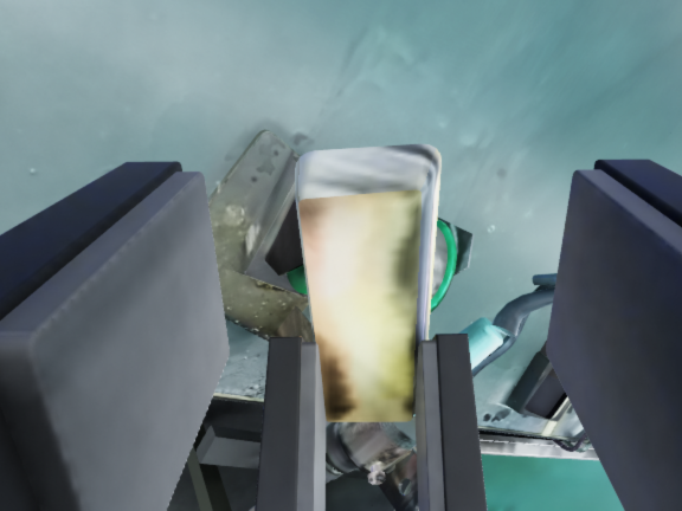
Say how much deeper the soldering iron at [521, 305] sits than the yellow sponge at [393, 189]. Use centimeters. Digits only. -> 15.3
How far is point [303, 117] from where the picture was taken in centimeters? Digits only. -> 35.9
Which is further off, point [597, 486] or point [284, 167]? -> point [597, 486]
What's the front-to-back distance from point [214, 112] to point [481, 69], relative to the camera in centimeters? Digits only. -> 6.7
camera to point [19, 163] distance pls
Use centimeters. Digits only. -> 30.4
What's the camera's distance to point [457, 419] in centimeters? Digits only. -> 10.4
